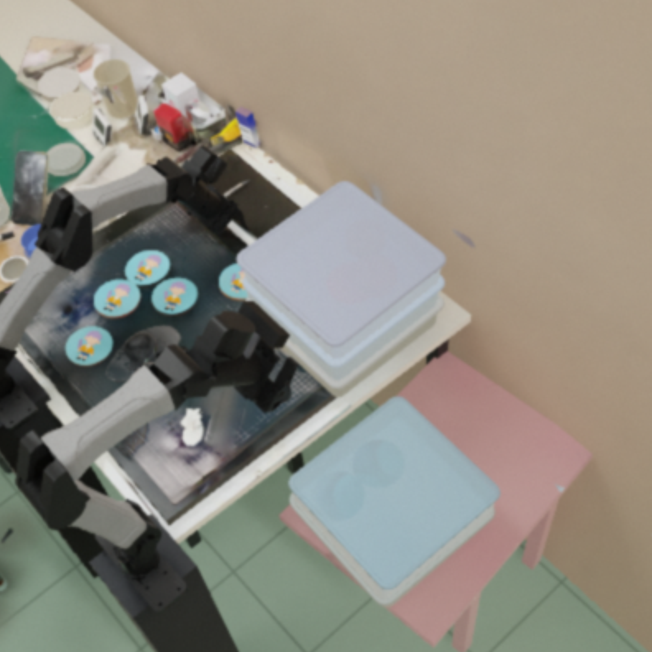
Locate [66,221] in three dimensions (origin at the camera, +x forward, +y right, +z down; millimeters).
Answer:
(1836, -490, -196)

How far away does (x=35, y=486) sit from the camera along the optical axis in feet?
4.50

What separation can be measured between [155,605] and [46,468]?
45.1cm

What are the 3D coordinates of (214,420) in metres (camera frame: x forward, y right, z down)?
(1.881, -0.218, 0.185)

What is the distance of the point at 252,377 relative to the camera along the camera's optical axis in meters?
1.53

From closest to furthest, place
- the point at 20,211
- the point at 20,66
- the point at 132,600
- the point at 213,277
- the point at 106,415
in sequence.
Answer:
1. the point at 106,415
2. the point at 132,600
3. the point at 213,277
4. the point at 20,211
5. the point at 20,66

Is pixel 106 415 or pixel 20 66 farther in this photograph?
pixel 20 66

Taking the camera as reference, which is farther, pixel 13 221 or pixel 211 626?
pixel 13 221

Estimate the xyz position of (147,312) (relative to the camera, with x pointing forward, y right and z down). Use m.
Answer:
(2.048, -0.379, -0.029)

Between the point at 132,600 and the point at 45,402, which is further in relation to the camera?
the point at 45,402

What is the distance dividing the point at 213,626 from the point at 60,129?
1.28 m

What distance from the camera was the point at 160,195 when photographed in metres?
1.90

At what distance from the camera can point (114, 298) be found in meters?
2.06

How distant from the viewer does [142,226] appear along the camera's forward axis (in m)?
2.19

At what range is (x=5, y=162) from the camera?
7.789 ft

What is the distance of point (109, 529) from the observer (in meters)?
1.52

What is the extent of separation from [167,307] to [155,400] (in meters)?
0.68

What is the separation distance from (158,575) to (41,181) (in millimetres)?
1004

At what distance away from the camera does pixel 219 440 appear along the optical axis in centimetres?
185.5

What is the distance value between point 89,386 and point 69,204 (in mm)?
371

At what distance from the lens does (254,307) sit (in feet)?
4.98

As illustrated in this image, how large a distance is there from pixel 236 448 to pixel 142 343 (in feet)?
1.00

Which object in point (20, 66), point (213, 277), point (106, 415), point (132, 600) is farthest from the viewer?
point (20, 66)
